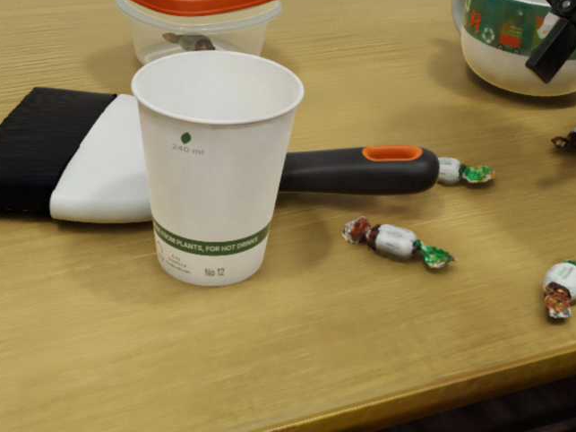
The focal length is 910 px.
<question>Can you estimate how long the white paper cup located at [220, 233] is? Give it in millimeters. Digits only.</question>
<answer>128</answer>
<question>Which is at a greater distance from the camera, the sweet located at [557, 296] or the white brush located at [86, 146]?</question>
<answer>white brush</answer>
<question>How wide is the white paper cup located at [220, 233], so I know how far to open the claw? Give it in millimeters. Digits only.</question>
<answer>74</answer>
<question>how far away is the white paper cup located at [220, 233] from the camera in this shot
Give it in millimeters. Digits only.</question>
<answer>479</answer>
